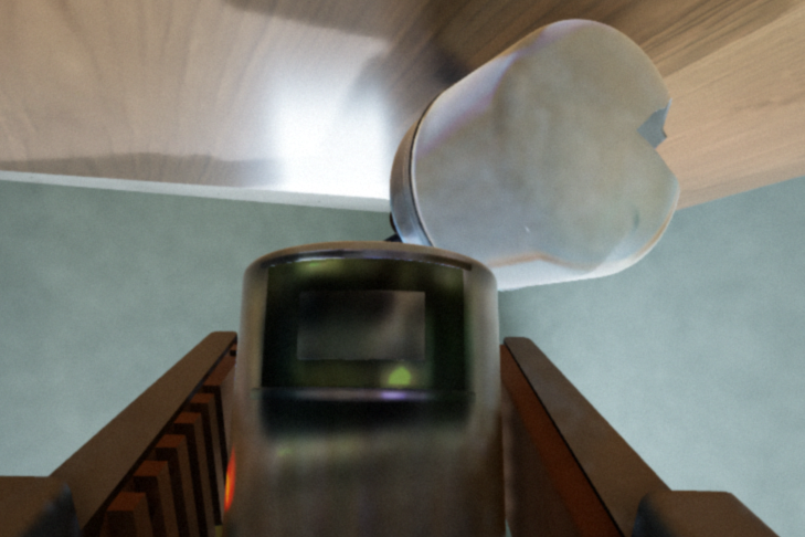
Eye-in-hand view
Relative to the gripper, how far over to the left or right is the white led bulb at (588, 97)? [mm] right by 67
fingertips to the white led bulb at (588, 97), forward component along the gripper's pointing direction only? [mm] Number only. 101
